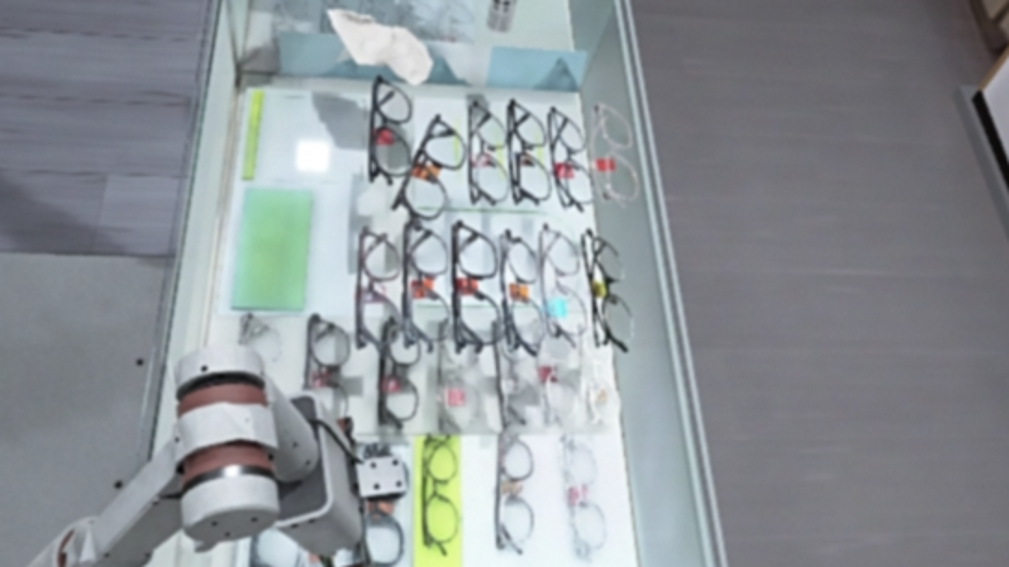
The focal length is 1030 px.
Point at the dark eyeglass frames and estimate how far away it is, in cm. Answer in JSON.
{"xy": [519, 258], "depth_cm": 111.5}
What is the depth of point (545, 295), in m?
1.114
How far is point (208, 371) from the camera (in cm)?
53.6
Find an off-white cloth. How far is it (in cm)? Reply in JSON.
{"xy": [408, 60], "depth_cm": 126.1}
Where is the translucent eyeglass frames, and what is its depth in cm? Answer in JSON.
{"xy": [574, 310], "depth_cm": 110.0}
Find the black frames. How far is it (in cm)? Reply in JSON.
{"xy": [622, 327], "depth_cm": 109.7}
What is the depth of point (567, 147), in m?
1.215
